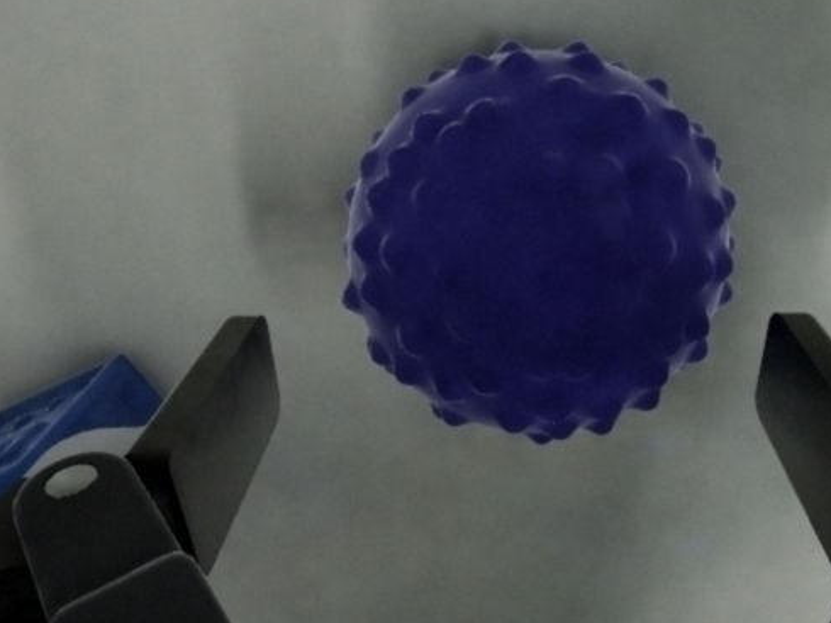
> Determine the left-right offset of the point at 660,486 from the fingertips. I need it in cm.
right: 5.0 cm
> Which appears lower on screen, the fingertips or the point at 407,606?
the point at 407,606
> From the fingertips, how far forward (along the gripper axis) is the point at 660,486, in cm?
7.1 cm
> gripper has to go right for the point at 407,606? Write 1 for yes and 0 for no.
0
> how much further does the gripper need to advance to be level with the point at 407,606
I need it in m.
0.073 m
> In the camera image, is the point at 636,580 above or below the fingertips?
below
